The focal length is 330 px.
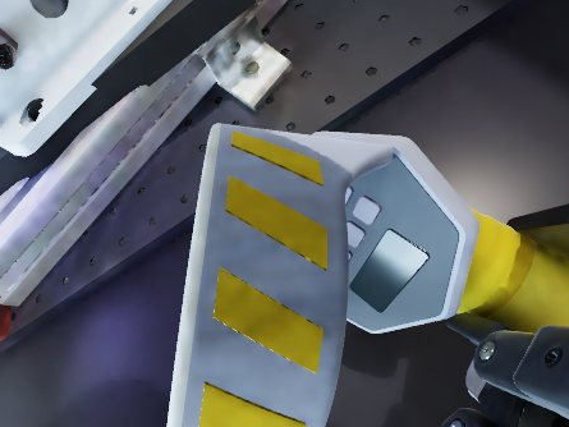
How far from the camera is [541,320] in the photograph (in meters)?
0.11

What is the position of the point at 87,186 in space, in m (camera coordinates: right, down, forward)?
(-0.135, -0.018, 0.196)

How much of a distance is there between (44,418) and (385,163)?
0.24m

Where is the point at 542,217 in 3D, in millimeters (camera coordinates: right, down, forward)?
(65, 2, 107)

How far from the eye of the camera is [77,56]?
0.529ft

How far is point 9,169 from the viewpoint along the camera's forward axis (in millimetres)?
165

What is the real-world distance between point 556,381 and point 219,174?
55mm

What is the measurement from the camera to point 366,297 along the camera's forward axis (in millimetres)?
118

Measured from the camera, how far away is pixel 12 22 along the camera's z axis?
136mm

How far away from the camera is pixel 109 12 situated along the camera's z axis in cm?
16.4

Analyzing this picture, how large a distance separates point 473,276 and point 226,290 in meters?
0.09

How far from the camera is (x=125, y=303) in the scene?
192 millimetres

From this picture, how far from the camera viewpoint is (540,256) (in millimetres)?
112

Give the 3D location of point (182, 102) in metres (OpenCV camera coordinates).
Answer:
(-0.071, -0.072, 0.206)

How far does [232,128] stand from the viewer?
6.8 centimetres

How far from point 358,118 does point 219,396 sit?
18.5 cm

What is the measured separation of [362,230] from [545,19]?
17.0 centimetres
